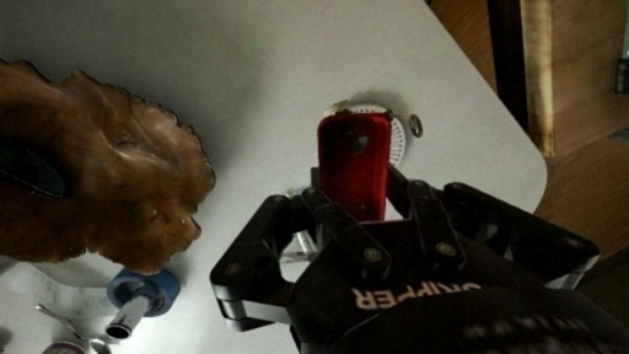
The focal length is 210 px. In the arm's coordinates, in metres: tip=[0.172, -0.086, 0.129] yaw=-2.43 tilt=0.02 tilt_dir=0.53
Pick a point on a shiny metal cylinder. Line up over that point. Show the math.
Shiny metal cylinder: at (124, 320)
Spot straight below the gripper: (335, 142)
Error right in the picture: about -0.290 m
Error up in the picture: about -0.205 m
Picture right, in the arm's axes = (cos(yaw), sin(yaw)) = (cos(-2.43), sin(-2.43)) = (-0.757, -0.653)
Picture up, in the arm's axes = (-sin(yaw), cos(yaw)) = (0.653, -0.757)
Move = error right * picture right + error up * picture up = -0.290 * (-0.757, -0.653) + (-0.205) * (0.653, -0.757) = (0.086, 0.345) m
New position = tip + move = (0.172, -0.086) + (0.086, 0.345) = (0.258, 0.259) m
Length of the move = sqrt(0.086^2 + 0.345^2) = 0.356 m
Lined up to begin with (within 0.02 m)? 0.356 >= 0.02, so no
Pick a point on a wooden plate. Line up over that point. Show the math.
Wooden plate: at (111, 215)
Spot straight below the gripper: (335, 142)
Error right in the picture: about -0.284 m
Error up in the picture: about -0.071 m
Picture right, in the arm's axes = (cos(yaw), sin(yaw)) = (cos(-2.43), sin(-2.43)) = (-0.757, -0.653)
Picture up, in the arm's axes = (-sin(yaw), cos(yaw)) = (0.653, -0.757)
Move = error right * picture right + error up * picture up = -0.284 * (-0.757, -0.653) + (-0.071) * (0.653, -0.757) = (0.169, 0.239) m
New position = tip + move = (0.172, -0.086) + (0.169, 0.239) = (0.341, 0.153) m
Length of the move = sqrt(0.169^2 + 0.239^2) = 0.293 m
Lined up to begin with (within 0.02 m)? 0.293 >= 0.02, so no
